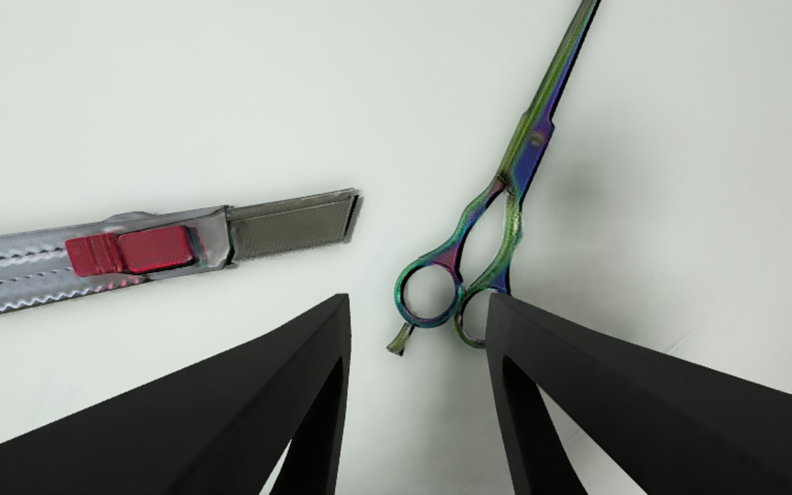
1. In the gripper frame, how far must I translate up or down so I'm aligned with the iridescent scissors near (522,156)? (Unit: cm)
up 1.8 cm
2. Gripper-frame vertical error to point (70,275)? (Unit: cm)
down 1.2 cm
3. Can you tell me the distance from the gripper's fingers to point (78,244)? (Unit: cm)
11.6 cm
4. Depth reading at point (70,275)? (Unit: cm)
13.6 cm
